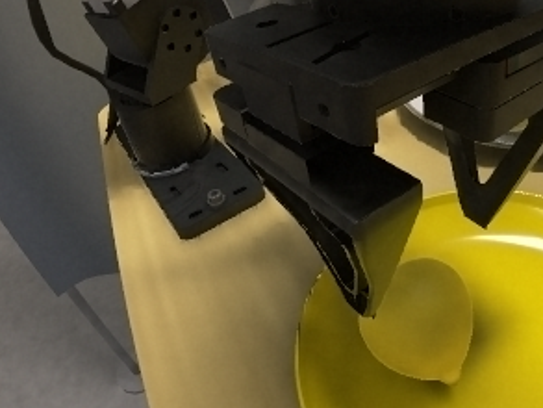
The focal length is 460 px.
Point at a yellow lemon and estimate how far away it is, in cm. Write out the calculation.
Position in the image: (423, 288)
Edge pixels: (401, 374), (435, 259)
Span in the image = √((435 − 401)² + (374 − 259)²) = 120 px
True span ≈ 5.1 cm
Depth = focal length × true span / span in the image = 460 × 5.1 / 120 = 19.6 cm
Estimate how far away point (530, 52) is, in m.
0.092
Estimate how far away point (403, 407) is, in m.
0.196
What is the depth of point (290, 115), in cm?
9.5
